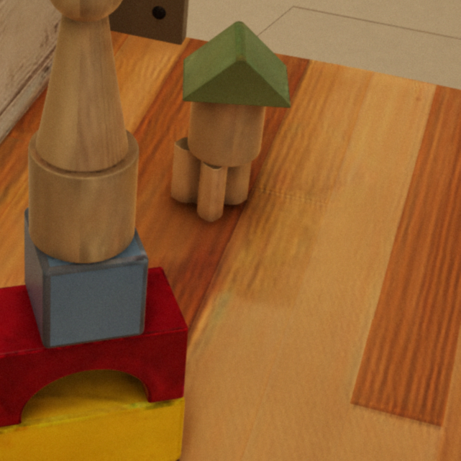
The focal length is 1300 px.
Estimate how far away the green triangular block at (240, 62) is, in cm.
49.7
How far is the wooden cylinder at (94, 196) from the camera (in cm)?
34.9
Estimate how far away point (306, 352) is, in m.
0.455
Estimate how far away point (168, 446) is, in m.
0.404
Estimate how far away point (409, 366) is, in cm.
45.3
